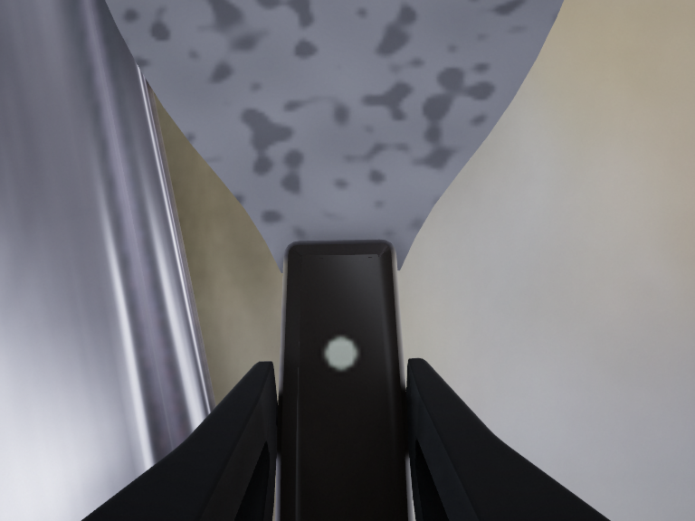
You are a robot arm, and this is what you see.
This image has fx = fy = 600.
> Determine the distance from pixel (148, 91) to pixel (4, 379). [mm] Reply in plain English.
Around 94mm, point to point.
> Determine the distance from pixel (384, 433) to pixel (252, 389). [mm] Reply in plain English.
Around 28mm, point to point.
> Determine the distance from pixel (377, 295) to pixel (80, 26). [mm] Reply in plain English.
Around 139mm, point to point.
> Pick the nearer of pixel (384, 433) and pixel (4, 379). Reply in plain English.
Pixel (384, 433) is in front.
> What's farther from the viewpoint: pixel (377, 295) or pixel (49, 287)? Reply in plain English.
Pixel (49, 287).
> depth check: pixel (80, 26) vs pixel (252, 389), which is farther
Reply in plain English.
Pixel (80, 26) is farther.
